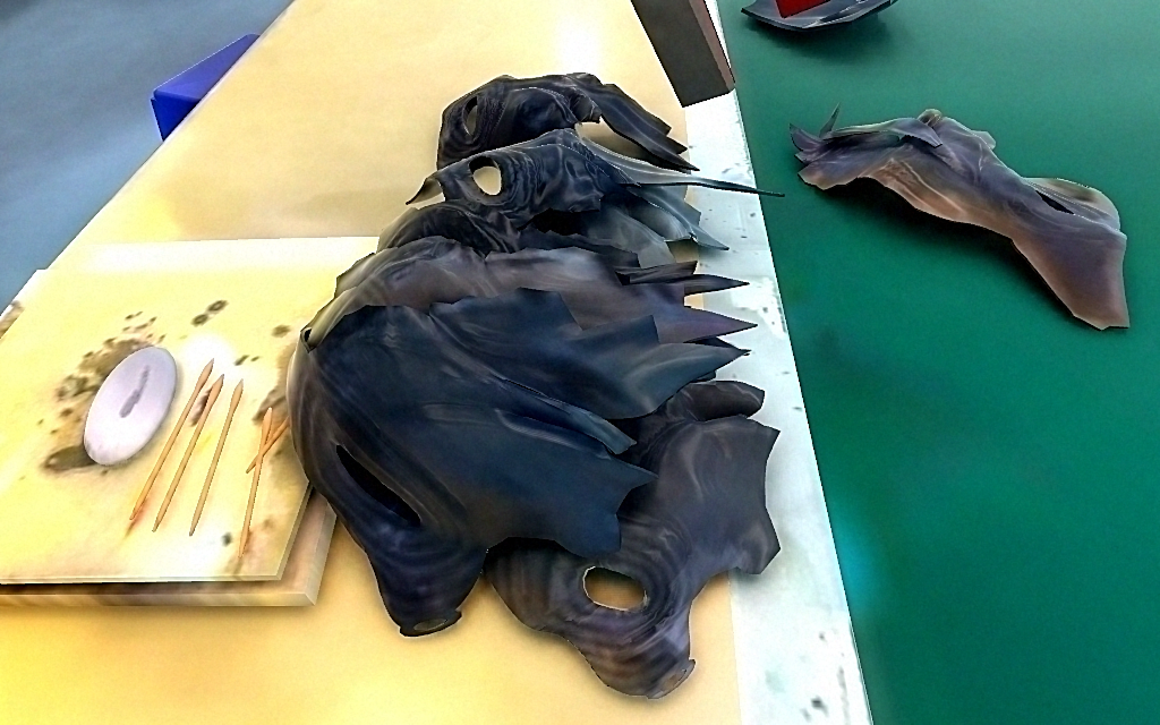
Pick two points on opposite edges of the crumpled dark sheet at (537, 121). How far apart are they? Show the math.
True size ≈ 13.3 cm
Edge pixels: (441, 121), (663, 121)
Apparent size = 663 − 441 = 222 px
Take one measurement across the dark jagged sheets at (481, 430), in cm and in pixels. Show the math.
True size ≈ 12.3 cm
Edge pixels: (328, 499), (679, 343)
Apparent size = √((679 − 328)² + (499 − 343)²) = 384 px
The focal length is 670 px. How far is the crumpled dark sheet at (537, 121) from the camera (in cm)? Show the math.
Distance = focal length × true size ÷ apparent size = 670 × 13.3 ÷ 222 = 40.1 cm
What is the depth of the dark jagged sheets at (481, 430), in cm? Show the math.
Distance = focal length × true size ÷ apparent size = 670 × 12.3 ÷ 384 = 21.5 cm
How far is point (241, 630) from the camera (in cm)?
21.0
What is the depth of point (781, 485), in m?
0.237
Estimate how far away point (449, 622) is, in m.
0.205
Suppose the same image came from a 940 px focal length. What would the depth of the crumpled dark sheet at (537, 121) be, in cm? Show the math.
Distance = focal length × true size ÷ apparent size = 940 × 13.3 ÷ 222 = 56.3 cm
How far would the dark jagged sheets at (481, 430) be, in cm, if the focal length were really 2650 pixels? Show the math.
Distance = focal length × true size ÷ apparent size = 2650 × 12.3 ÷ 384 = 84.9 cm
